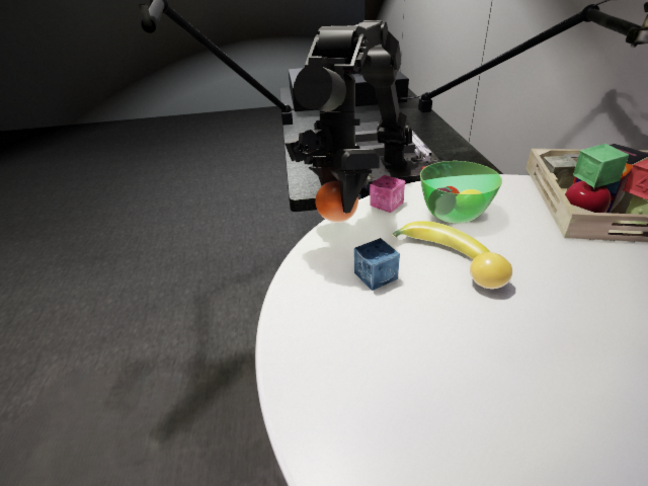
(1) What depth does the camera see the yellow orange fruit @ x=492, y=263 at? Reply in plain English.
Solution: Somewhere near 59.8 cm.
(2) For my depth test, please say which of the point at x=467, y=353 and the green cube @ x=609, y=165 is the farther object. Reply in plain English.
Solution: The green cube @ x=609, y=165 is farther.
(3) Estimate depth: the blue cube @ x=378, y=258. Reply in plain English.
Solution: 62.5 cm or so.
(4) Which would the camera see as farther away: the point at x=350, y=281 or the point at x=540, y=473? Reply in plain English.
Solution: It's the point at x=350, y=281.
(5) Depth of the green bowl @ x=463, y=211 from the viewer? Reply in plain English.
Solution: It's roughly 73.5 cm from the lens.
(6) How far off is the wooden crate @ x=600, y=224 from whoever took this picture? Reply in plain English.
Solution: Its depth is about 69.8 cm.
